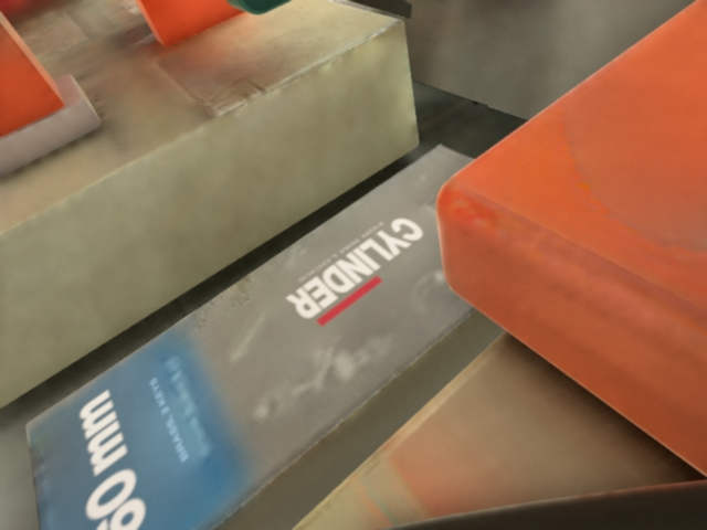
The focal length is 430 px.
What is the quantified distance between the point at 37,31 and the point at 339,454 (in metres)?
0.27

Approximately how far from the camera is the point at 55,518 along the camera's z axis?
3.07 inches

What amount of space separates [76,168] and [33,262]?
0.084 feet

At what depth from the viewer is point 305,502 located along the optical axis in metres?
0.09

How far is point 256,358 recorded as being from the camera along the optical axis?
9.0 cm

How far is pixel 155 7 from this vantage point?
14.7 centimetres

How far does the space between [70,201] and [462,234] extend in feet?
0.32

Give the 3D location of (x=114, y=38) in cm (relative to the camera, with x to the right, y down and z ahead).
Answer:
(-10.1, -9.6, 18.2)

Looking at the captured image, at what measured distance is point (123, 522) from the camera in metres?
0.07

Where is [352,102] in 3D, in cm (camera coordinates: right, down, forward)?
(0.0, -5.0, 13.1)

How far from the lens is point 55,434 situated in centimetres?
9.0

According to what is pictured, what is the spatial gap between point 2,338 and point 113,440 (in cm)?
5.2

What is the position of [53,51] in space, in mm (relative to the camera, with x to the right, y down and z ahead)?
(-133, -95, 190)

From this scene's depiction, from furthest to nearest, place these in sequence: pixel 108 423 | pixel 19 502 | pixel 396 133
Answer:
pixel 396 133 → pixel 19 502 → pixel 108 423

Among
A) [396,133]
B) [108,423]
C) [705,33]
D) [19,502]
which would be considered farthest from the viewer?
[396,133]

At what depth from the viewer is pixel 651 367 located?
1.45 inches

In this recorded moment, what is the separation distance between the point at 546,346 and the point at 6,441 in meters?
0.15

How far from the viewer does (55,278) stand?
110 mm

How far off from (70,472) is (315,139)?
0.332 ft

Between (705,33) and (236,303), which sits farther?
(236,303)

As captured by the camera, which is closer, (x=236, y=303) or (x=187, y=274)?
(x=236, y=303)

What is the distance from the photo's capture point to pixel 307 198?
0.14 metres

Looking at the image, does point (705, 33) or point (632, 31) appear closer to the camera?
point (705, 33)
